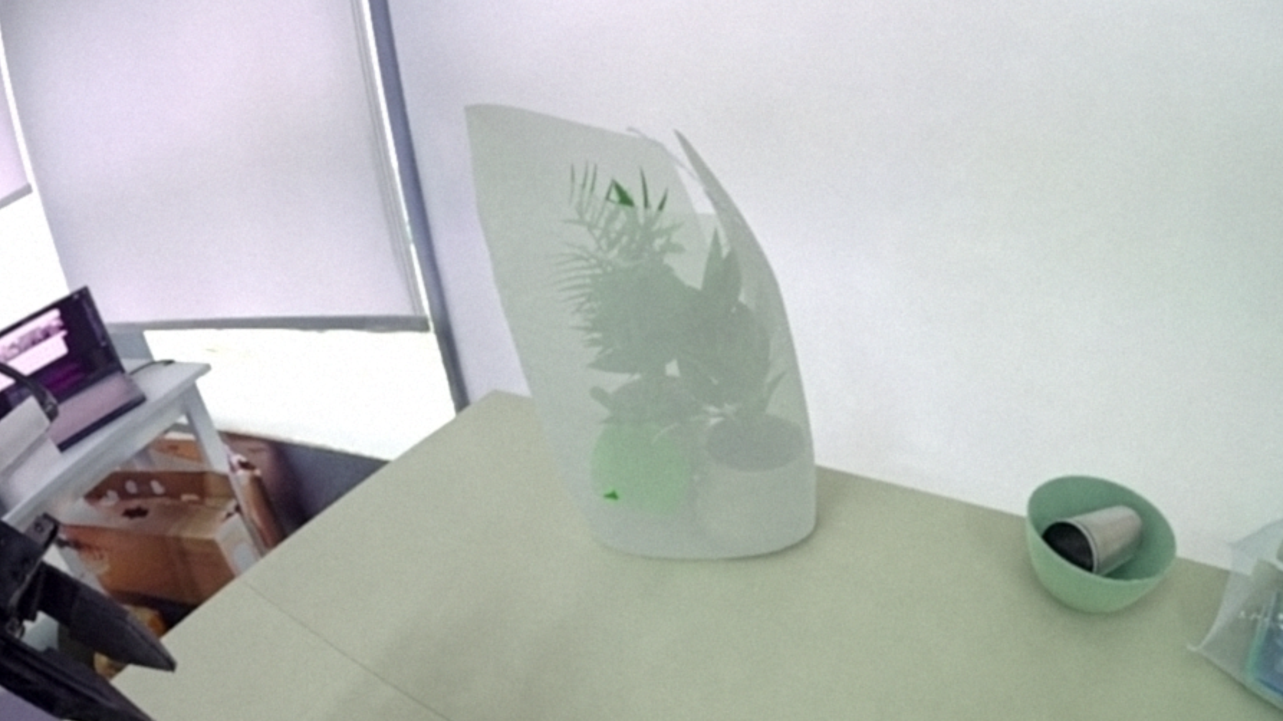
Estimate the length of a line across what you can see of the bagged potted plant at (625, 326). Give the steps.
True span ~ 18.2 cm
Edge pixels: (517, 353), (780, 289)
Span in the image = sqrt((780 - 517)**2 + (353 - 289)**2) = 271 px
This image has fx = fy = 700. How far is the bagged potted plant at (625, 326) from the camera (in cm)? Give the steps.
Distance = focal length * true span / span in the image = 700 * 18.2 / 271 = 47.0 cm
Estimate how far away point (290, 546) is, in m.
0.65
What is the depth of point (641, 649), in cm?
50.6
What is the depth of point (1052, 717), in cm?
40.2
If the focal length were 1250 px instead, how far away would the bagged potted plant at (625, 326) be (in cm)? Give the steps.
Distance = focal length * true span / span in the image = 1250 * 18.2 / 271 = 83.9 cm
